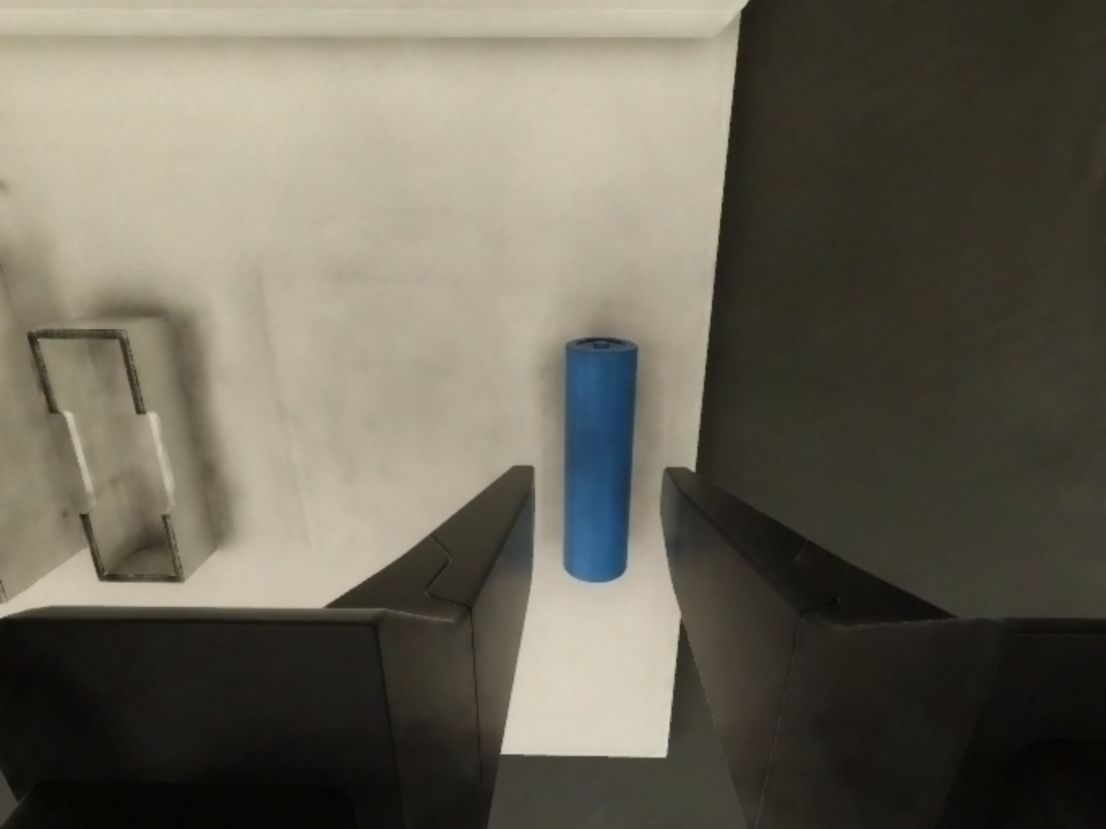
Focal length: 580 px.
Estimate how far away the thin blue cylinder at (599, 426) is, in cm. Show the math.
True span ≈ 5.0 cm
Opposite edges: (598, 582), (601, 337)
Apparent span = √((601 − 598)² + (582 − 337)²) = 245 px
Depth = focal length × true span / apparent span = 580 × 5.0 / 245 = 11.8 cm
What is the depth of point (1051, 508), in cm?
13.5
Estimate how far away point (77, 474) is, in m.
0.130
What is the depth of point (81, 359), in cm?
11.6
